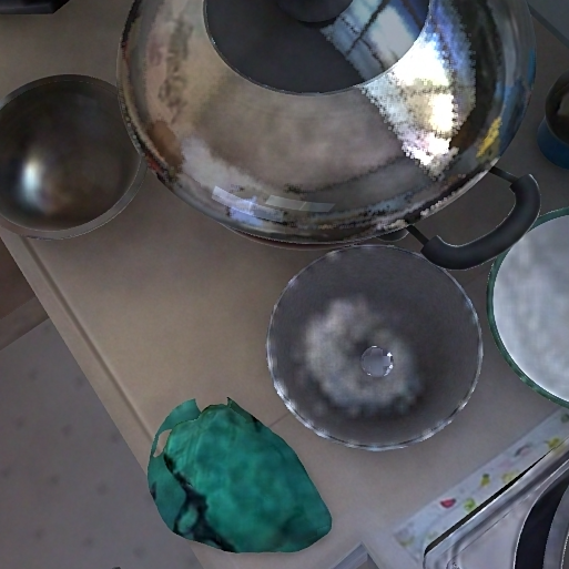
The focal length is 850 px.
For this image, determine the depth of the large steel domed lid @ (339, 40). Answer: About 61.3 centimeters.
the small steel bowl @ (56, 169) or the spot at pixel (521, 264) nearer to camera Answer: The spot at pixel (521, 264).
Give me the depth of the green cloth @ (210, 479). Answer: About 74.2 centimeters.
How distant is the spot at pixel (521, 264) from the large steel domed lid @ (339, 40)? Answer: About 28.0 centimeters.
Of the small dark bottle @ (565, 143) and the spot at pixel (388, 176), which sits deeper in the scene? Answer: The small dark bottle @ (565, 143).
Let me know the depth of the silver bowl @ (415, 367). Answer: About 78.2 centimeters.
